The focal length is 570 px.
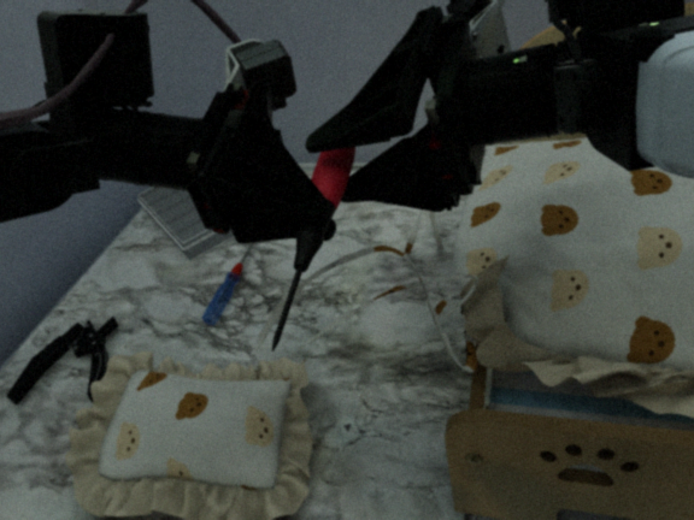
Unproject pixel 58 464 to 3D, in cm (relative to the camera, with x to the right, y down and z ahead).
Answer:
(-33.2, 23.5, 64.9)

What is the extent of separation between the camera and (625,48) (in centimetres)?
24.8

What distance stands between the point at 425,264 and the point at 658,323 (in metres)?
0.38

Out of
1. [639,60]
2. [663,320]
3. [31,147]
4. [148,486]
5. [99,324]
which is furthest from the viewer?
[99,324]

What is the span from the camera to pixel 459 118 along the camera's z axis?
14.20 inches

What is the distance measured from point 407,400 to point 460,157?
0.33 meters

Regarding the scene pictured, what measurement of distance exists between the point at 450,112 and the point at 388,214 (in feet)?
1.78

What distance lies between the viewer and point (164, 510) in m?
0.55

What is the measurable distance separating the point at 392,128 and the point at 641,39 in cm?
15.0

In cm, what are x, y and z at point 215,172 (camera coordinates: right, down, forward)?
(-8.7, -5.8, 37.6)

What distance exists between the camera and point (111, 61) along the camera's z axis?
1.303 feet

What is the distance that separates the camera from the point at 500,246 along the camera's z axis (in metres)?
0.52

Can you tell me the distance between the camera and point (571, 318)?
1.508ft

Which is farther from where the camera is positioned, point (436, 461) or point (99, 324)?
point (99, 324)

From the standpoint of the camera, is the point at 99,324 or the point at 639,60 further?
the point at 99,324

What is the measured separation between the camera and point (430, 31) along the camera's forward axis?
1.229 ft

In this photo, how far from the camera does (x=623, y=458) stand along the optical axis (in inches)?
16.15
